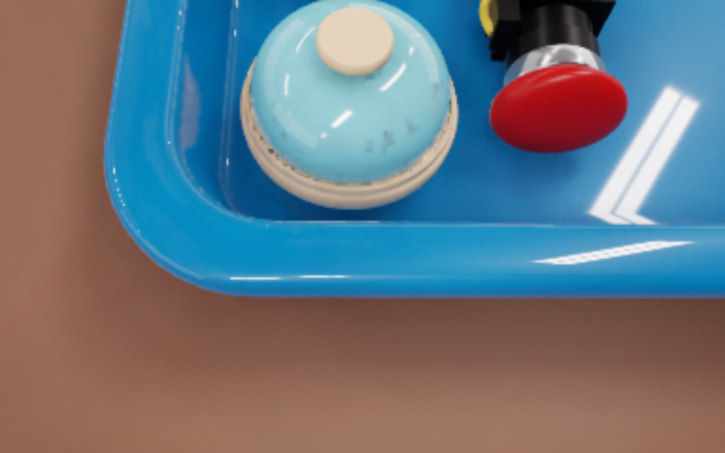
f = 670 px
I'd like the distance from the camera to the light blue bell located at (333, 136). Round it.
=> ~18 cm
Camera distance of the point at (608, 238)? Round it.
=> ~17 cm
Would the point at (378, 138) be farther from the viewpoint than the point at (597, 151)?
=> Nope
Need depth of the point at (450, 208) from the camera. Round it.
=> ~20 cm
What's the distance to the point at (418, 397) from the camera position? Round it.
=> ~19 cm
Along the viewing direction, how far away is the point at (359, 406)? Round it.
=> ~18 cm
Quick sanity check: the point at (314, 435) more than 43 cm out from the camera?
=> Nope
